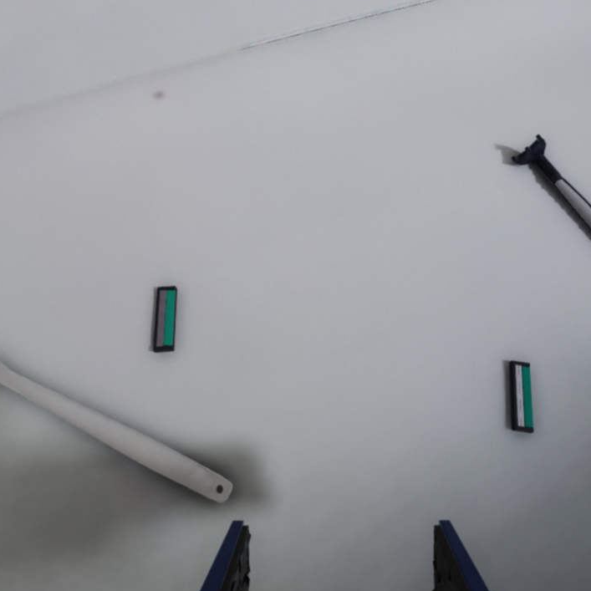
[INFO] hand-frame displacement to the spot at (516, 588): right by 3.4 in, down by 2.1 in and forward by 2.3 in
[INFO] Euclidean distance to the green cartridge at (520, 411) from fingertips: 5.3 in
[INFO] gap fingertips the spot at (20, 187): 11.2 in
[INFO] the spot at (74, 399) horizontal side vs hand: left
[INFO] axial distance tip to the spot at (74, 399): 3.1 in
